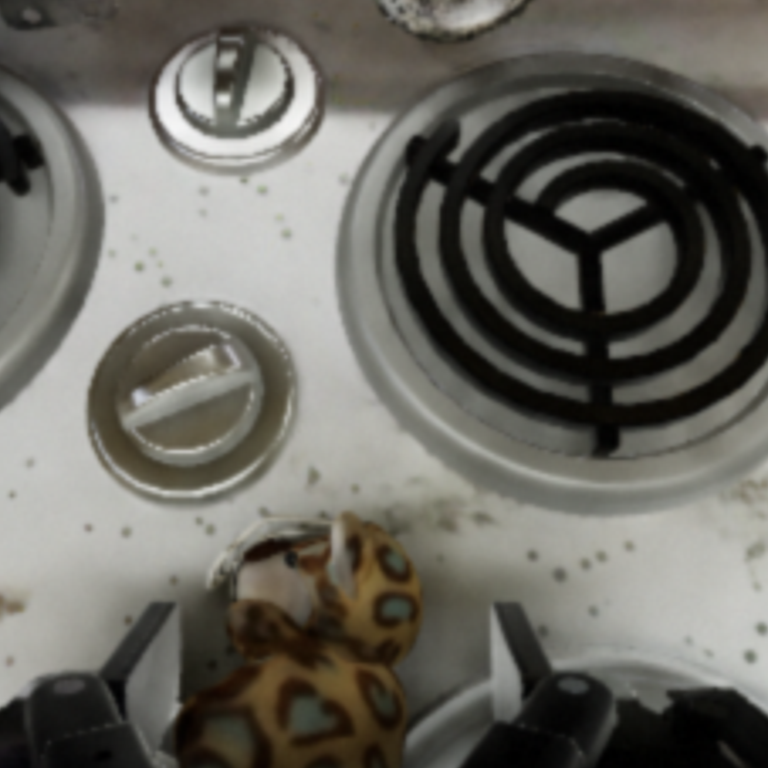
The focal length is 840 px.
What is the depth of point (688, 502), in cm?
20.2
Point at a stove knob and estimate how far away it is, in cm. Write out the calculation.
Position in the image: (218, 82)
Edges: (194, 128), (275, 47)
Size in pixels = √((275 − 194)² + (128 − 47)²) = 115 px
Physical size ≈ 3.5 cm
Depth = focal length × physical size / size in pixels = 840 × 3.5 / 115 = 25.6 cm
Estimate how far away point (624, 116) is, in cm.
23.9
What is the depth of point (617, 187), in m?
0.231
